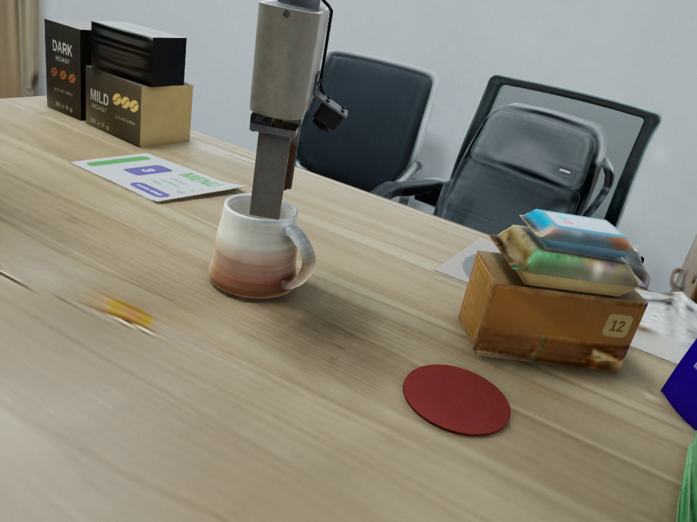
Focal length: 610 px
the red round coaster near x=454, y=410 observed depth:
0.496 meters
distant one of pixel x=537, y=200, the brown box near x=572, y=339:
Pixel x=537, y=200
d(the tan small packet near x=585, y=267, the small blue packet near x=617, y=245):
0.036 meters
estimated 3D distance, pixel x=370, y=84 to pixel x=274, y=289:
1.436 meters
